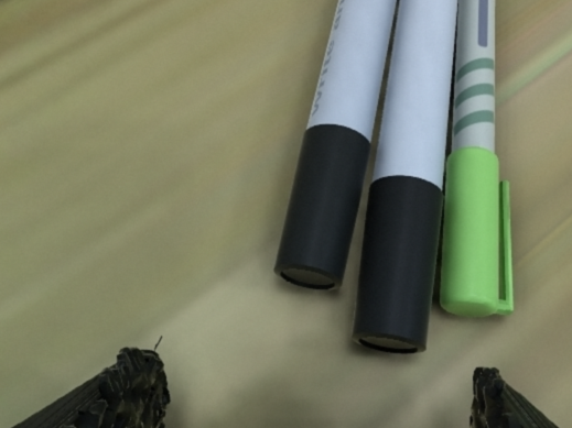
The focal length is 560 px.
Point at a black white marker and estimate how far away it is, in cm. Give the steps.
Position in the image: (423, 91)
Endpoints: (393, 43), (453, 51)
Apparent size = √((453 − 393)² + (51 − 43)²) = 61 px
True size ≈ 1.6 cm
Distance = focal length × true size / apparent size = 560 × 1.6 / 61 = 14.7 cm
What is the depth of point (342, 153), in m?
0.13
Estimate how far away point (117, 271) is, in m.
0.14
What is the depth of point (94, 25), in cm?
17.7
